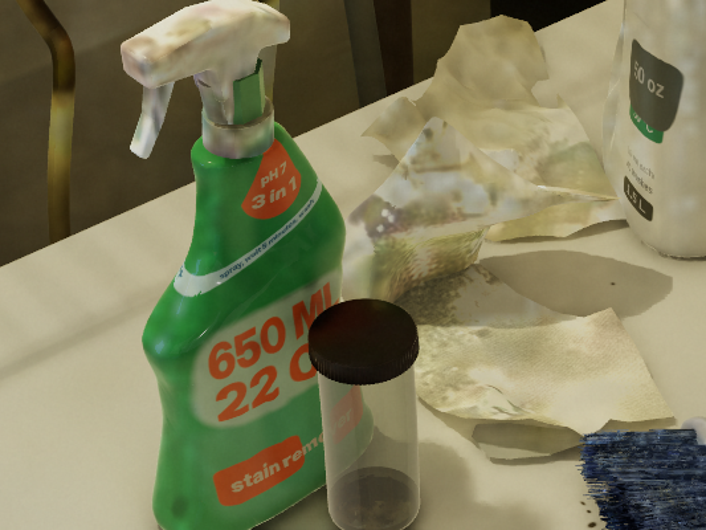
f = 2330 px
How much further away from here is the surface at (11, 127) than the soiled crumpled paper towel located at (571, 362), in cm?
=> It's 44.3 cm deeper.
Compute the depth of the surface at (635, 500) in camera coordinates. Give it in cm.
=> Estimated at 104.5 cm.
distance camera the tall white bottle located at (657, 117)
Give it in cm.
=> Around 122.9 cm.
